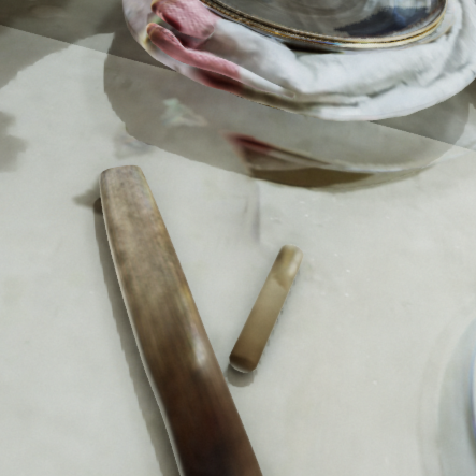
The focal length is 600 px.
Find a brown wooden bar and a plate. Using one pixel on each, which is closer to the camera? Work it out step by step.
Brown wooden bar: at (167, 343), depth ≈ 38.9 cm
Plate: at (287, 37), depth ≈ 55.3 cm
Compare the depths: 38.9 < 55.3
Answer: brown wooden bar
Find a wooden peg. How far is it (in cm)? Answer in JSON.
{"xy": [255, 339], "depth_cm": 42.0}
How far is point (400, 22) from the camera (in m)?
0.663
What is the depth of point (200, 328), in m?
0.405
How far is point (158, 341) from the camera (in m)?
0.390
